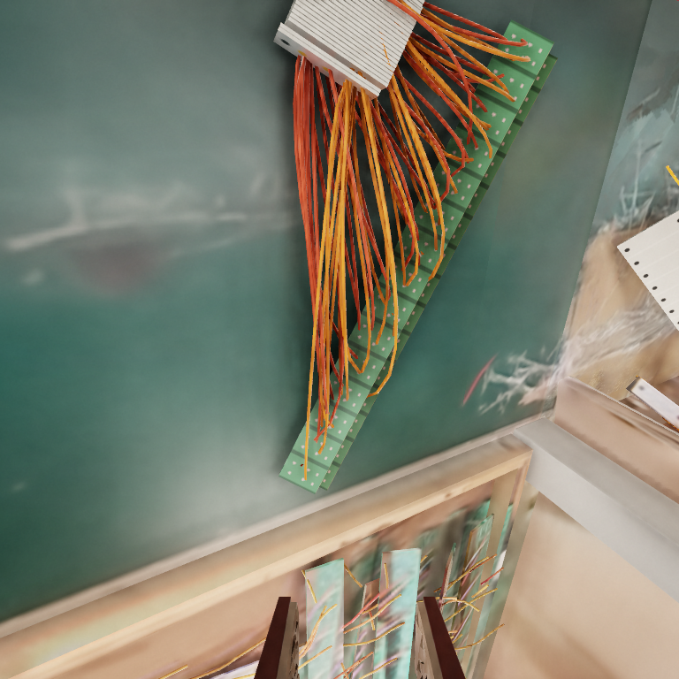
* **EE-frame vertical error point 419,243:** Up 0.124 meters
* **point 334,628 lateral position vs fingertips:** Left 0.012 meters
* **sideways alignment to the wired panels seen at 394,621:** Right 0.032 meters
* **Cam view up-or-down from the gripper axis for point 640,167:** Up
* **L/R of point 419,243 w.r.t. gripper:** Right
* **forward reach from the jaw tips to the wired panels seen at 394,621:** 0.194 meters
